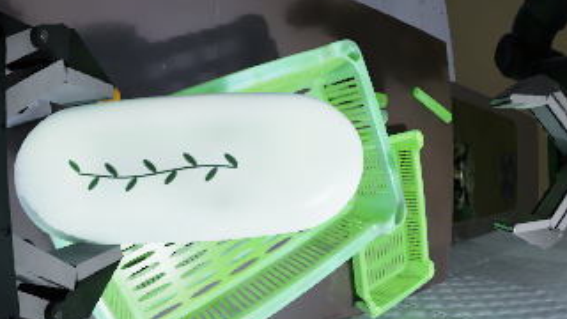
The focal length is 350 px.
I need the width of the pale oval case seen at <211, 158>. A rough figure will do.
6 centimeters.
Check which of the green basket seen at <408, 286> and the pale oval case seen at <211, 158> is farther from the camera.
The green basket.
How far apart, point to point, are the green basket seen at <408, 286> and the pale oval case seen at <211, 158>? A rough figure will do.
60 centimeters.
